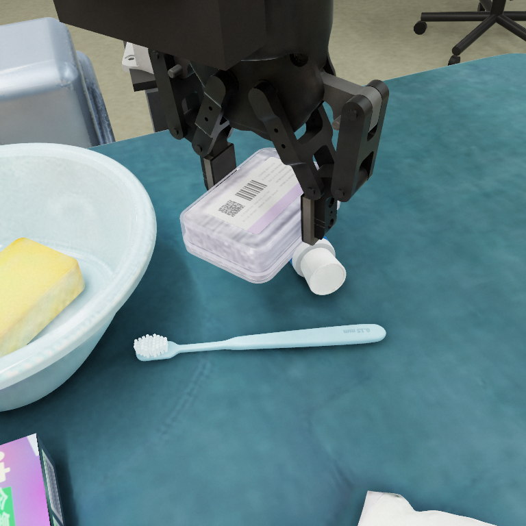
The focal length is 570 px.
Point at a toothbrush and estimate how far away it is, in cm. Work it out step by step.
Position in the image: (157, 344)
Edges: (134, 348), (383, 328)
Apparent size = √((383 − 134)² + (348 − 328)²) = 250 px
Real size ≈ 18.6 cm
Depth = focal length × real size ÷ apparent size = 570 × 18.6 ÷ 250 = 42.4 cm
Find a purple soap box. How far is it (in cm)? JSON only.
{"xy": [253, 246], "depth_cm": 31.6}
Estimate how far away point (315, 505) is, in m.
0.346
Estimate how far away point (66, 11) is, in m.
0.236
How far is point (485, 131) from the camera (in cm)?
62.3
